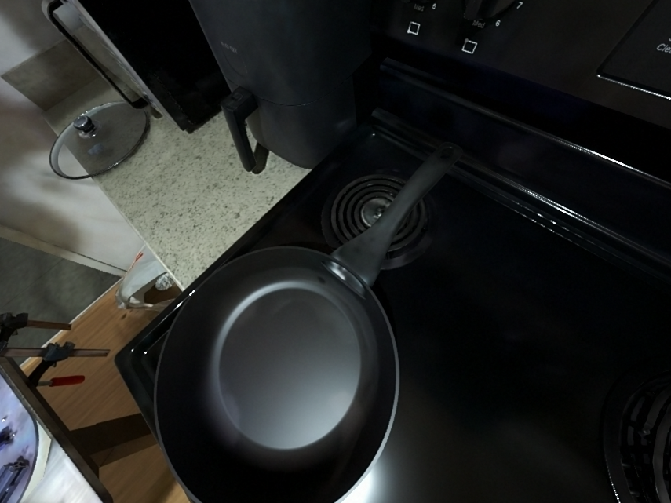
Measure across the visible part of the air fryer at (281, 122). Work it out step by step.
True size ≈ 22.3 cm
Opposite edges: (227, 122), (357, 122)
Apparent size = 357 - 227 = 130 px
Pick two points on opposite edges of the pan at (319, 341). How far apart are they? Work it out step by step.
True size ≈ 24.8 cm
Opposite edges: (190, 295), (396, 348)
Apparent size = sqrt((396 - 190)^2 + (348 - 295)^2) = 213 px
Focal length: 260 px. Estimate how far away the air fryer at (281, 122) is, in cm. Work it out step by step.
Depth = focal length * true size / apparent size = 260 * 22.3 / 130 = 44.6 cm
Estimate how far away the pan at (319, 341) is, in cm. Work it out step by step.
Depth = focal length * true size / apparent size = 260 * 24.8 / 213 = 30.3 cm
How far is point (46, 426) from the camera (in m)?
0.457
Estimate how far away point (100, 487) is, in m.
0.417
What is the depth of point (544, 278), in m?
0.335
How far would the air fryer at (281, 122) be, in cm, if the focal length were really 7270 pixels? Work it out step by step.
Depth = focal length * true size / apparent size = 7270 * 22.3 / 130 = 1247.1 cm
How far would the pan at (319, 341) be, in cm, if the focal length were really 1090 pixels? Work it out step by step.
Depth = focal length * true size / apparent size = 1090 * 24.8 / 213 = 126.9 cm
